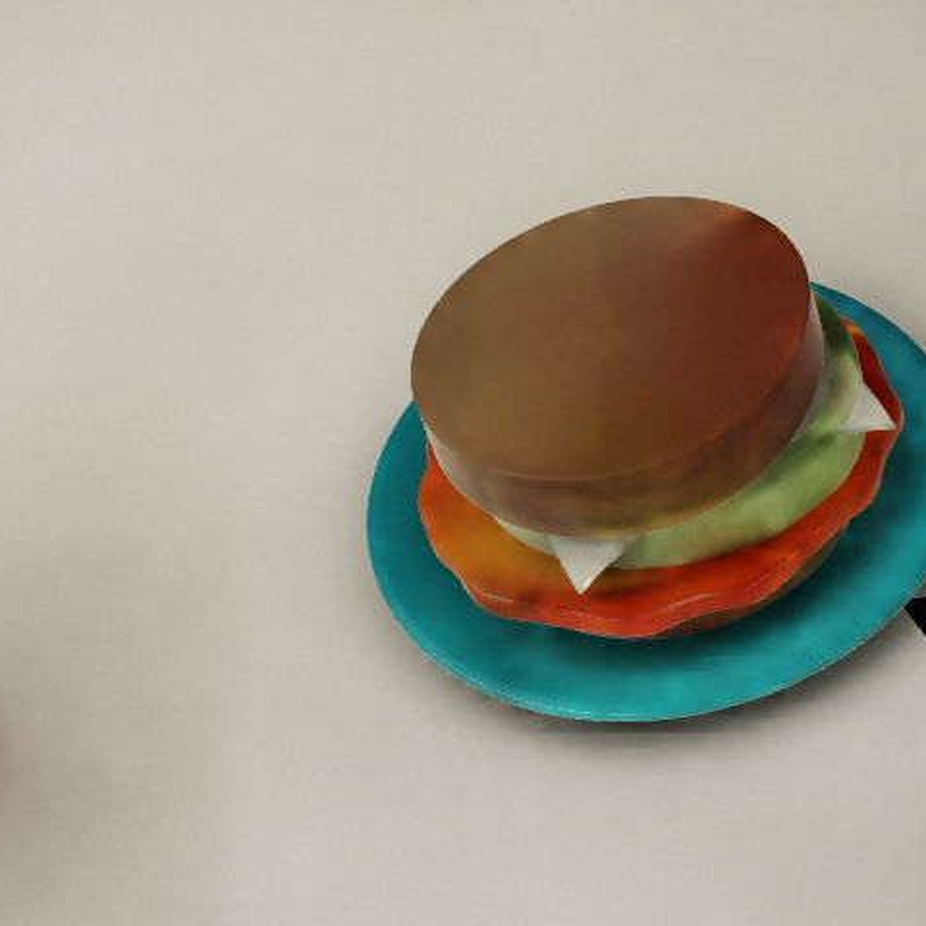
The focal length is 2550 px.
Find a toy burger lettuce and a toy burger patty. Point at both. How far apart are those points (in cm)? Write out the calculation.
Toy burger lettuce: at (759, 519), depth ≈ 40.2 cm
Toy burger patty: at (531, 363), depth ≈ 41.5 cm
Difference across the image ≈ 4.3 cm
Depth difference = 41.5 - 40.2 = 1.3 cm
Straight-line distance = sqrt(difference across the image^2 + depth difference^2) = sqrt(4.3^2 + 1.3^2) = 4.5 cm
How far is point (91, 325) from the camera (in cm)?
51.5
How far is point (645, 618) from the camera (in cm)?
40.3
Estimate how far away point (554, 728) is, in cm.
42.1
